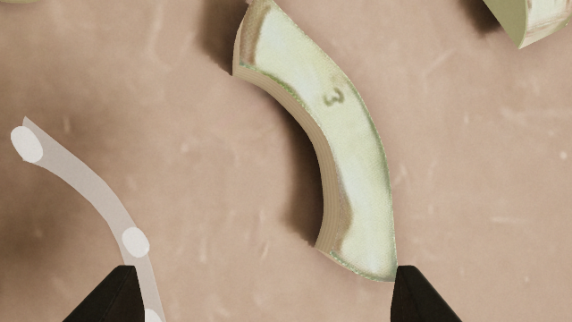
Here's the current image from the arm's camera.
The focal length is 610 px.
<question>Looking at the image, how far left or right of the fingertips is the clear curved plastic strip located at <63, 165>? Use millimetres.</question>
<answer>65 mm to the left or so.</answer>
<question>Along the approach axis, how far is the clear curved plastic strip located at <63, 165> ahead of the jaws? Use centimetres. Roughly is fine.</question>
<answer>Approx. 7 cm.</answer>
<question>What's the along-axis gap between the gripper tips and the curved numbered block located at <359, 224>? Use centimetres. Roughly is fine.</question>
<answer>About 6 cm.</answer>
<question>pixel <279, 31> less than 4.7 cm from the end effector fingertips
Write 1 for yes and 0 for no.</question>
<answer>0</answer>
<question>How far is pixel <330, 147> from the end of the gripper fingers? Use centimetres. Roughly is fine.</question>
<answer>Around 8 cm to pixel <330, 147>.</answer>
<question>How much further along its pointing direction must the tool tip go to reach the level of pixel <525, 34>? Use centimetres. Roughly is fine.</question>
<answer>Estimated 11 cm.</answer>
